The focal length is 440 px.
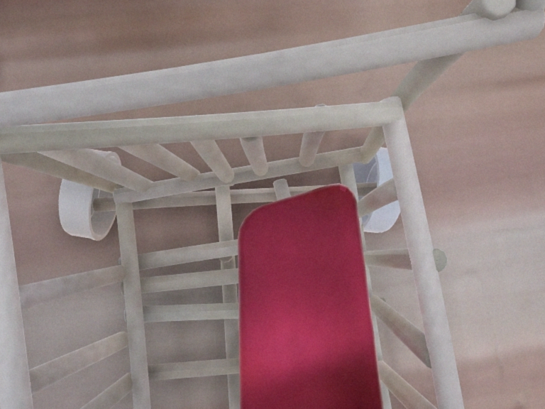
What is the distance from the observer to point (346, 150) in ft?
0.464

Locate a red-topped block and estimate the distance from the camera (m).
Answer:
(279,281), 0.102 m

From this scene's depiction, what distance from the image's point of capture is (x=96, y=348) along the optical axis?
4.51 inches

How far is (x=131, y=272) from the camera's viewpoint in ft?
0.437

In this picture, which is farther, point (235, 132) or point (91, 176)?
point (91, 176)

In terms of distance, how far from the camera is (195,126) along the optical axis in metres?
0.082

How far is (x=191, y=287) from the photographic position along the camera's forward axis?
5.50 inches

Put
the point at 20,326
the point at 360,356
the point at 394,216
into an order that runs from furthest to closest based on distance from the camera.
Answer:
the point at 394,216 > the point at 360,356 > the point at 20,326

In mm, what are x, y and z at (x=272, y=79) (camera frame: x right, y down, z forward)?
(0, -16, 59)

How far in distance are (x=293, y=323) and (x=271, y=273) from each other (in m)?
0.012

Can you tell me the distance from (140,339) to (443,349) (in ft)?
0.284

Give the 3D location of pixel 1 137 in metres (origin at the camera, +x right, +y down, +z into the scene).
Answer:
(-0.046, -0.012, 0.077)

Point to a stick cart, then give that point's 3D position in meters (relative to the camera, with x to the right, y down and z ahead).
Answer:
[378, 177], at (0.035, -0.009, 0.147)

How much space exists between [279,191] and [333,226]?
0.053 m

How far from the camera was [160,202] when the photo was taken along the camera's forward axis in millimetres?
156

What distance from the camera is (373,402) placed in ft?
0.327

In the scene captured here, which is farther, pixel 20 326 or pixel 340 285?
pixel 340 285

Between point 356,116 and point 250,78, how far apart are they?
34mm

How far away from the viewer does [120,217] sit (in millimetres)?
135
